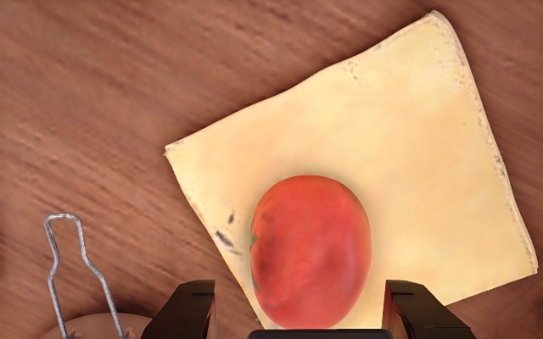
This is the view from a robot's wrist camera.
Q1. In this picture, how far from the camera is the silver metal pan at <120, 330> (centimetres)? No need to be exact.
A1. 20 cm

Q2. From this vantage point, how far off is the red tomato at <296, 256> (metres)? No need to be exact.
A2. 0.18 m

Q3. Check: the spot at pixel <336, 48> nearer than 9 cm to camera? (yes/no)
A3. no

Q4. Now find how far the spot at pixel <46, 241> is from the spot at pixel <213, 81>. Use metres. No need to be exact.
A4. 0.09 m

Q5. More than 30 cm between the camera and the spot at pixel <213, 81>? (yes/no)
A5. no

